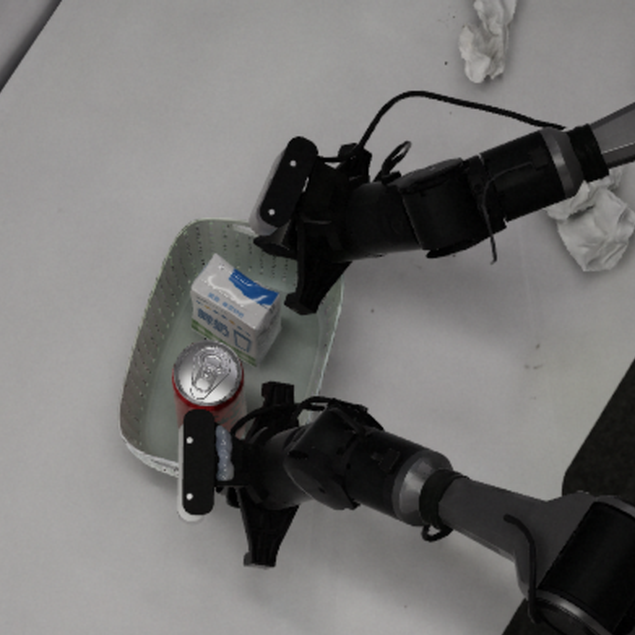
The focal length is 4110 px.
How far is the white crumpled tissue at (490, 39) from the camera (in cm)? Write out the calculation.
True span ≈ 4.4 cm
Edge pixels: (459, 34), (508, 43)
Span in pixels = √((508 − 459)² + (43 − 34)²) = 50 px
Depth = focal length × true span / span in pixels = 4110 × 4.4 / 50 = 361.7 cm
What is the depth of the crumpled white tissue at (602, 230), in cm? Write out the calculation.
True span ≈ 6.3 cm
Edge pixels: (570, 254), (631, 210)
Span in pixels = √((631 − 570)² + (254 − 210)²) = 75 px
Depth = focal length × true span / span in pixels = 4110 × 6.3 / 75 = 345.2 cm
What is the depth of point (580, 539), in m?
2.887
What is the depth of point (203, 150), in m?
3.446
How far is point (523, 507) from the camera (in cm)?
291.5
